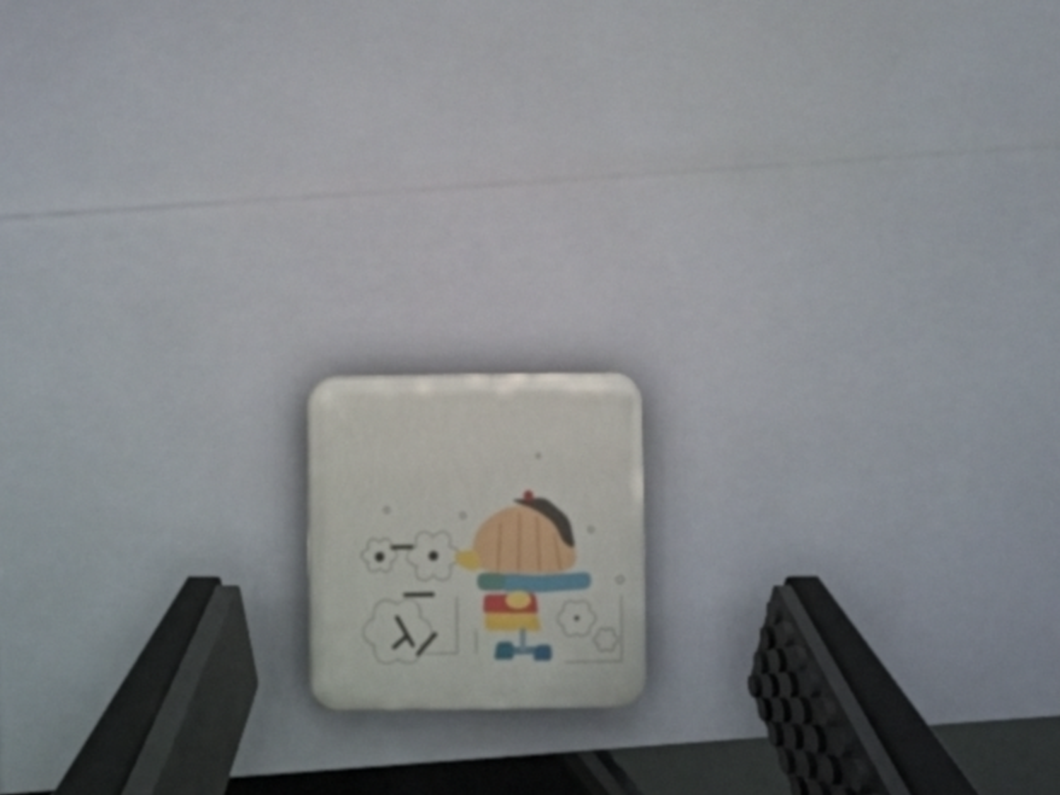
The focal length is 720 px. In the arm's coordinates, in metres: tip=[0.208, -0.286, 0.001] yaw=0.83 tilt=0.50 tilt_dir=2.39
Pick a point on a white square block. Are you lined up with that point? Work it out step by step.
White square block: pixel (473, 512)
Spot straight below the gripper: (497, 570)
Gap right in the picture ≈ -0.005 m
Gap up in the picture ≈ 0.009 m
Picture right, in the arm's axes = (cos(yaw), sin(yaw)) = (cos(0.83), sin(0.83)) = (0.675, 0.738)
Picture up, in the arm's axes = (-sin(yaw), cos(yaw)) = (-0.738, 0.675)
Move = gap right × picture right + gap up × picture up = -0.005 × (0.675, 0.738) + 0.009 × (-0.738, 0.675) = (-0.010, 0.002) m
Goal = tip + move = (0.208, -0.286) + (-0.010, 0.002) = (0.198, -0.284) m
Length of the move = √((-0.010)² + 0.002²) = 0.010 m
Lined up (within 0.02 m)? 0.010 < 0.02, so yes
